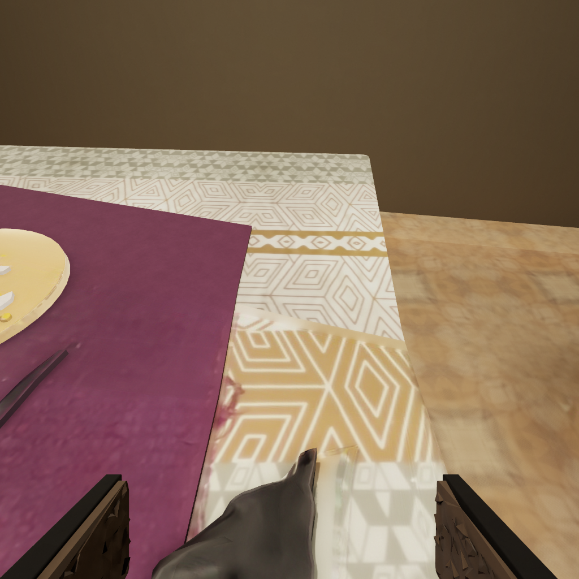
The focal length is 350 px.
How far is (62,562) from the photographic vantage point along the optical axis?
2.55 inches

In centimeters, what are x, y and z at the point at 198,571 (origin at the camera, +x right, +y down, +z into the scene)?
(-4.3, 13.4, 16.7)

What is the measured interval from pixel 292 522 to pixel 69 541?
0.150 metres

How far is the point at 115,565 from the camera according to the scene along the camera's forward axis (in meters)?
0.084

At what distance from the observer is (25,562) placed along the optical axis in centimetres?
6.4

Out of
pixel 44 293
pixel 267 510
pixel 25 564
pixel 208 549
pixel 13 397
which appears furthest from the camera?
pixel 44 293

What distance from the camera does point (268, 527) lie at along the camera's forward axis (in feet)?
0.636

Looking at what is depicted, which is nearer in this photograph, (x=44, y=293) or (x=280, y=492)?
(x=280, y=492)

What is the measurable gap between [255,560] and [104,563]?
5.20 inches

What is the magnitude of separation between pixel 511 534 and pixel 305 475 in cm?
15.4

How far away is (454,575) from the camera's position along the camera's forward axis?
80mm

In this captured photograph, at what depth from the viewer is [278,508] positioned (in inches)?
7.83

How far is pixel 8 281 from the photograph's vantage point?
1.117ft

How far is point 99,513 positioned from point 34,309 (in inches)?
11.92

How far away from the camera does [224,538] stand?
0.619 feet

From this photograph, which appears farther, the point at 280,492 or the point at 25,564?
the point at 280,492

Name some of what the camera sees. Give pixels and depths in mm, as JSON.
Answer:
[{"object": "black brush", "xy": [16, 396], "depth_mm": 254}]

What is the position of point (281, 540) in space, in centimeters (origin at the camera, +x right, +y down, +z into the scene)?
(-0.4, 13.4, 18.8)
